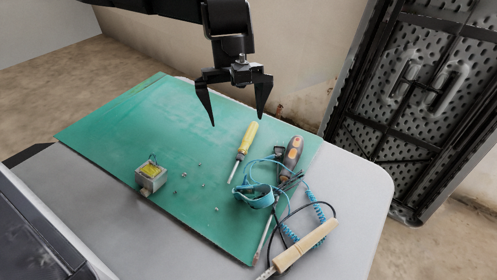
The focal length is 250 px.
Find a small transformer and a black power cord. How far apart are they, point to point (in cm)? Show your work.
Small transformer: pixel (150, 178), depth ≈ 41.2 cm
Black power cord: pixel (274, 231), depth ≈ 37.9 cm
Difference in the image plane ≈ 21.7 cm
Depth difference = 41.2 - 37.9 = 3.3 cm
Total distance = √(difference in the image plane² + depth difference²) = √(21.7² + 3.3²) = 21.9 cm
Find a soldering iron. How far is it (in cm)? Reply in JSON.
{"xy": [277, 266], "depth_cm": 33.7}
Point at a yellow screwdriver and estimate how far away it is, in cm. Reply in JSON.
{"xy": [239, 157], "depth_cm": 47.1}
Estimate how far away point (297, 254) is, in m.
0.348
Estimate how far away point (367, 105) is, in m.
1.080
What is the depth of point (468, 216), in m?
1.219
